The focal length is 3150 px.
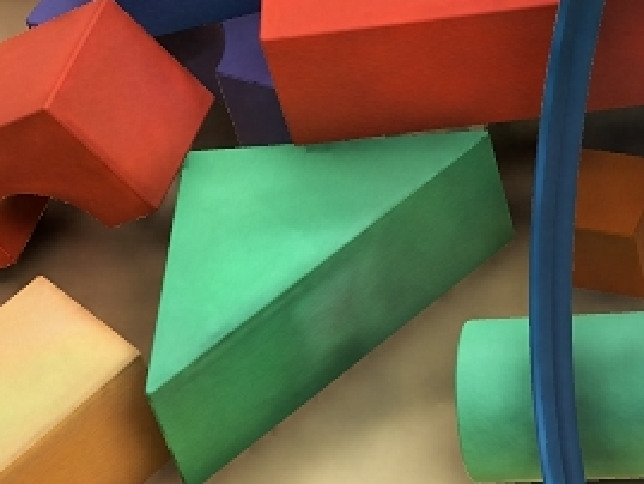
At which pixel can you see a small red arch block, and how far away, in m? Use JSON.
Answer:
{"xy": [27, 113], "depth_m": 0.722}

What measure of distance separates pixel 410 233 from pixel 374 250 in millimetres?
11

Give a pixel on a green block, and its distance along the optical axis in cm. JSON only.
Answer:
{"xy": [276, 312], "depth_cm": 71.3}

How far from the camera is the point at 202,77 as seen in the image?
2.631ft

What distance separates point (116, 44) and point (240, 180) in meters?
0.043

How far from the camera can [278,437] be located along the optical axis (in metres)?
0.734

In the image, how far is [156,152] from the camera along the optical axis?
737mm

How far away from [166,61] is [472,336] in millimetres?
107

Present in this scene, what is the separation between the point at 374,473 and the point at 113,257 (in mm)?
101

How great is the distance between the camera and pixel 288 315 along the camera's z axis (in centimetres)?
71.7

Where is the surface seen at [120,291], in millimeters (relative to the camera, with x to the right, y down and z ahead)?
(-49, 12, 774)

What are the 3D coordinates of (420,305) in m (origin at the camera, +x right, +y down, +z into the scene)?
(0.023, 0.015, 0.746)

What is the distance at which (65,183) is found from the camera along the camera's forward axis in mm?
738

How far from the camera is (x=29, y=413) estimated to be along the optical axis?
70.5 centimetres

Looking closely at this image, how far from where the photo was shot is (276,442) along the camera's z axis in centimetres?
73.3

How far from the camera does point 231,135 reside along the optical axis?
80.1 centimetres
